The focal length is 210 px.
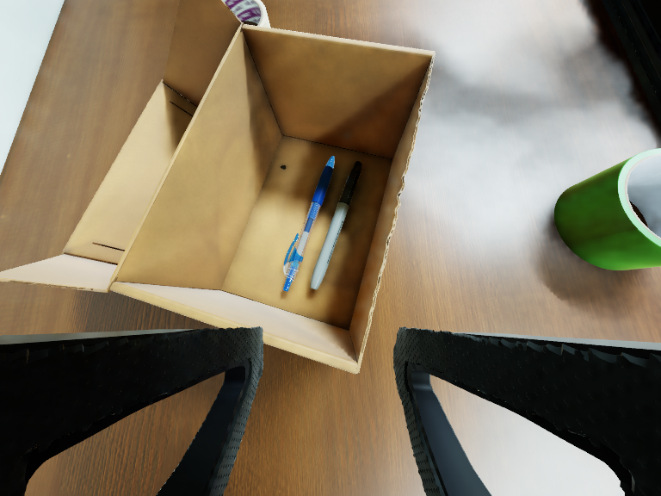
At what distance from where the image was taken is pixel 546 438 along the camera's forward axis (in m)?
0.168

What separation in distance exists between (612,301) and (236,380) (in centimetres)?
30.5

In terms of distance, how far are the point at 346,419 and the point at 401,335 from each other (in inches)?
6.30

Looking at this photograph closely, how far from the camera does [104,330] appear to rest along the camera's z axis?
204mm

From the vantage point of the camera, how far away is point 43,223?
0.766 feet

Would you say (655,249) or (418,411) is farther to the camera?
(655,249)

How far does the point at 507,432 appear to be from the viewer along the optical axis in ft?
0.557

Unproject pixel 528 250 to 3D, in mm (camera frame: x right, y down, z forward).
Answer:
(188, 2, 202)

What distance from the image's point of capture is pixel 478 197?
0.217 m

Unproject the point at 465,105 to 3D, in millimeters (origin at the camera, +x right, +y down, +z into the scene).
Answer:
(154, -163, 243)

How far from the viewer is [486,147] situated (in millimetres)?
229

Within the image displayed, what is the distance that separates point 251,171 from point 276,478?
26.2 cm

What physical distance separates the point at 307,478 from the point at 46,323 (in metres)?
0.284

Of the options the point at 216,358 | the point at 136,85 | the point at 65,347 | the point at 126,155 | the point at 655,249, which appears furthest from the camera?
the point at 136,85

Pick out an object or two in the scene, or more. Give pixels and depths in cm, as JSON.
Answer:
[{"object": "blue pen", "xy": [293, 264], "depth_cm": 19.5}, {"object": "green tape roll", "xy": [620, 242], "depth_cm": 16.5}]

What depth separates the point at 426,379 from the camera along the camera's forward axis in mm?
60

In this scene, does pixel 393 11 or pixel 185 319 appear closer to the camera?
pixel 185 319

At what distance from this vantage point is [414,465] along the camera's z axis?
16.8cm
